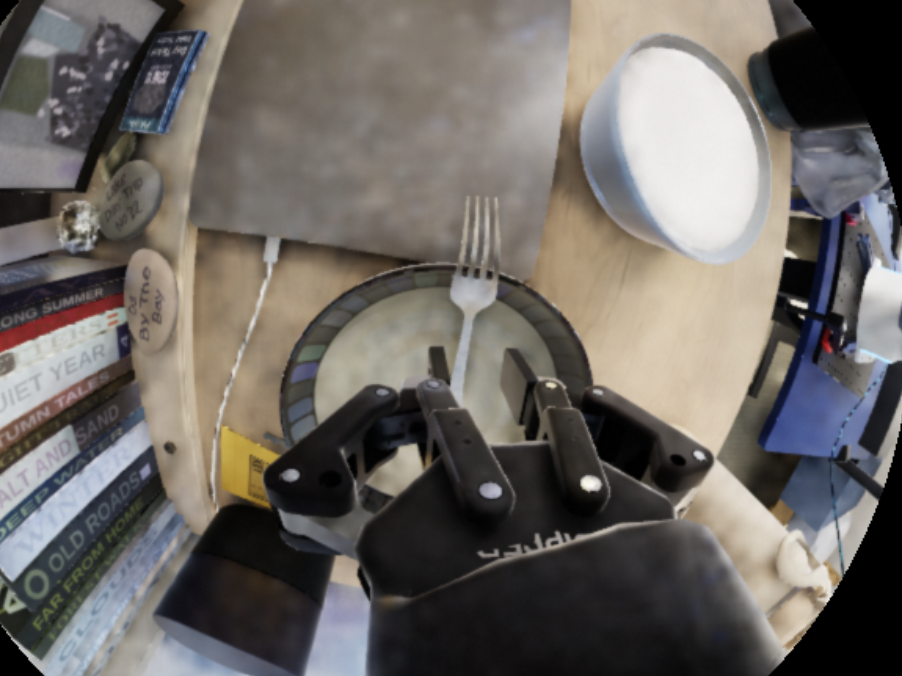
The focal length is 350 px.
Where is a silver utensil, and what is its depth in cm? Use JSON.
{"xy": [471, 303], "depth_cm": 18.6}
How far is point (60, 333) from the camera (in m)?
0.164
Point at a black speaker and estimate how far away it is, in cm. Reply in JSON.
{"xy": [259, 579], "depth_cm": 22.1}
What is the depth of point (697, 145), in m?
0.141
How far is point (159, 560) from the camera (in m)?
0.244
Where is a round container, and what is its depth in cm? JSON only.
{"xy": [680, 137], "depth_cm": 14.2}
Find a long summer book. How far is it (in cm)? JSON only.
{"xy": [107, 287], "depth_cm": 21.0}
